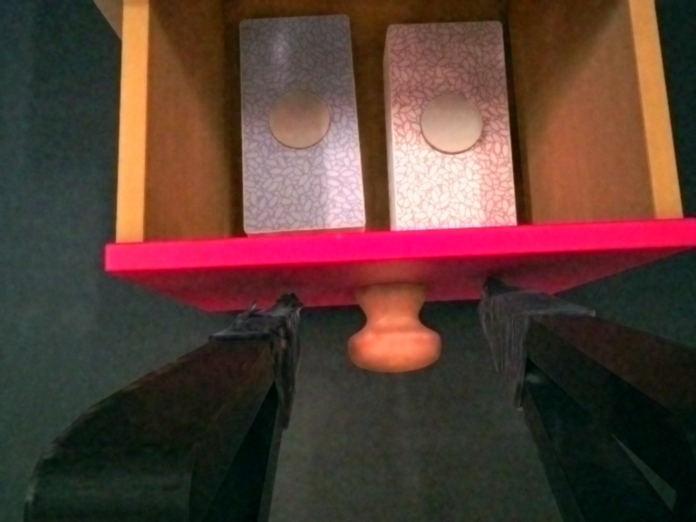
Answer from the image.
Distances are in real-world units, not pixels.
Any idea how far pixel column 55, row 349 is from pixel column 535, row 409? The 3D distance between pixel column 55, row 349 and pixel column 535, row 409 comes to 16.5 cm.
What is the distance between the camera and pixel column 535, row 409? The camera depth at pixel column 535, row 409 is 12.2 cm.
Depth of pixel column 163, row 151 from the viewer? From where the picture was taken, pixel column 163, row 151 is about 13.5 cm away.
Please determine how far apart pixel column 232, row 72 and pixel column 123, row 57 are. distance from pixel column 232, row 72 to pixel column 123, row 57 is roughly 9.1 cm
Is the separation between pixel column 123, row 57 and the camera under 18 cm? Yes
